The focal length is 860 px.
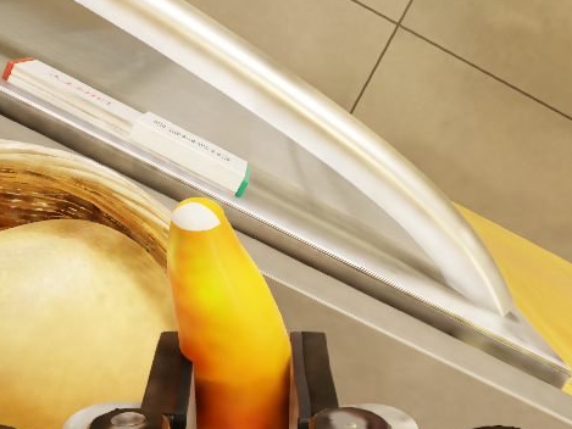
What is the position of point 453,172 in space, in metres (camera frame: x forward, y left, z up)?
(1.167, -0.223, 0.055)

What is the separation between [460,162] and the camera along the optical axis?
1.164 meters

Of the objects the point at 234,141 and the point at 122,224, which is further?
the point at 234,141

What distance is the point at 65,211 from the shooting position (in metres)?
0.274

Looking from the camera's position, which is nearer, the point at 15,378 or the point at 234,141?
the point at 15,378

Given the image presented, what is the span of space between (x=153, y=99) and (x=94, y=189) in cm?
25.1

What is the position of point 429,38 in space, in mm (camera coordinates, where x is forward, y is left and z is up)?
(1124, -183, 224)

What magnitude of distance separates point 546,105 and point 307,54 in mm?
321

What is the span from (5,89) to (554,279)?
26.00 inches

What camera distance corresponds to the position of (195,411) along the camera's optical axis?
15.0cm

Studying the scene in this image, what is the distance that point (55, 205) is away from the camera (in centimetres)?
27.0

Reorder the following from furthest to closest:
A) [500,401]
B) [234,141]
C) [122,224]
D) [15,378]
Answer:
[234,141]
[500,401]
[122,224]
[15,378]

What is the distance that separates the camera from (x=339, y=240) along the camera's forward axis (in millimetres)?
363

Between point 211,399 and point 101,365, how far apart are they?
0.291 ft

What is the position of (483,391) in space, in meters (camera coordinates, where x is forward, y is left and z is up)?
(0.309, -0.071, -0.064)

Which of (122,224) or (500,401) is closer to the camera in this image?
(122,224)

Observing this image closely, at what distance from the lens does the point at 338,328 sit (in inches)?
11.85

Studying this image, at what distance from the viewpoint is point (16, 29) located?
0.458 metres

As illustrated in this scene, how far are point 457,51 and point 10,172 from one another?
3.142 feet

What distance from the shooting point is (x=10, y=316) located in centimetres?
21.7

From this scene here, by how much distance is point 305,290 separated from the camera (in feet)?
0.982

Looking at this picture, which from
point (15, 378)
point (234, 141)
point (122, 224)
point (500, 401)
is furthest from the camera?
point (234, 141)

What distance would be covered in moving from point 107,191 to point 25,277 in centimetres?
3.1
